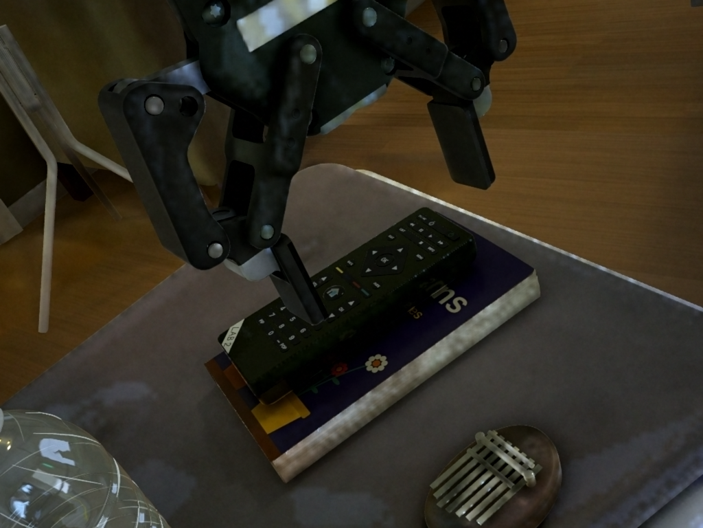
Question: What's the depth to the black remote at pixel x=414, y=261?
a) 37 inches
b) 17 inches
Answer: b

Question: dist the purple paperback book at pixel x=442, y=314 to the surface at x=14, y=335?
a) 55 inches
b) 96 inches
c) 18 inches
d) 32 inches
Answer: a

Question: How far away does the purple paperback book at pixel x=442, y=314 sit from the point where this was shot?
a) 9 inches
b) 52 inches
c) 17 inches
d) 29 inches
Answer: c

